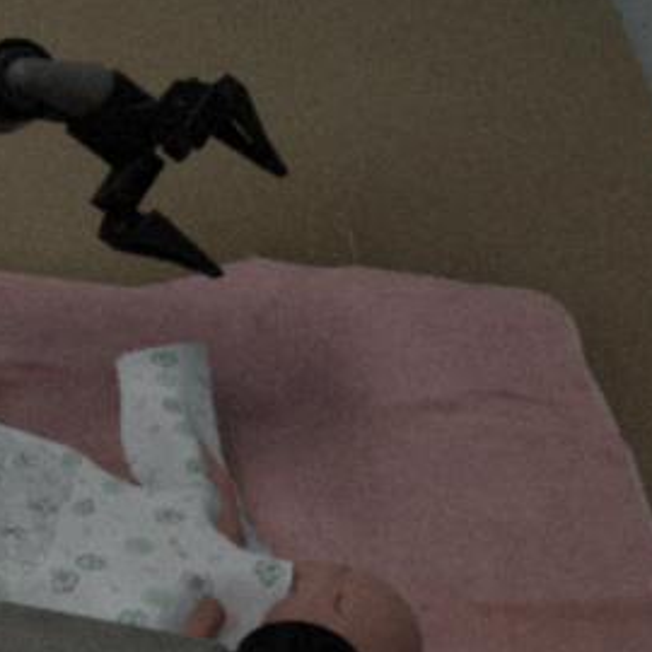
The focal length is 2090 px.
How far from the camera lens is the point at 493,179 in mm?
1998

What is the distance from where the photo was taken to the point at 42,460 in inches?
55.87

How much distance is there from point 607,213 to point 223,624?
801mm

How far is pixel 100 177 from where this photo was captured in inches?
71.47

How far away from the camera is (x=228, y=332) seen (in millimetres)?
1700

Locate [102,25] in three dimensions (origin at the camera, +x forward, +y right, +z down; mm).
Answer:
(2018, -217, -292)

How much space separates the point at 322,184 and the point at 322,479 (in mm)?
395

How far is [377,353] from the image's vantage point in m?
1.734

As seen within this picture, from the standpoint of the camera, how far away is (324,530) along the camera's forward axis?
155.3 cm

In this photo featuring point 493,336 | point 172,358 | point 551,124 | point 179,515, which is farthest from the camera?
point 551,124

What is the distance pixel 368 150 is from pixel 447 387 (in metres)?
0.336

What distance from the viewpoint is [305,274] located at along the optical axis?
1.789 metres

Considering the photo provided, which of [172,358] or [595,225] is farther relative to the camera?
[595,225]

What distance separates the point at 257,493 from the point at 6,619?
62.1cm

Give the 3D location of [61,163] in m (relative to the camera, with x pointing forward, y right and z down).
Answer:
(1.816, -0.231, -0.142)

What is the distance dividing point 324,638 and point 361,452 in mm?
683

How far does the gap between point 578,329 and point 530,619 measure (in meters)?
0.376

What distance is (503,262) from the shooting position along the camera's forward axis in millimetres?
1892

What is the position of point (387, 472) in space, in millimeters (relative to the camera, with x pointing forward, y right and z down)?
(1625, 47, 113)

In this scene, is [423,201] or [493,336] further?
[423,201]

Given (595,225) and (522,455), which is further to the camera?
(595,225)

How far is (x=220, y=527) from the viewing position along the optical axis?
1.415 metres

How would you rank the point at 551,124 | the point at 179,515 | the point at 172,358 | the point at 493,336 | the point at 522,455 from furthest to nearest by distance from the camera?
the point at 551,124 → the point at 493,336 → the point at 522,455 → the point at 172,358 → the point at 179,515
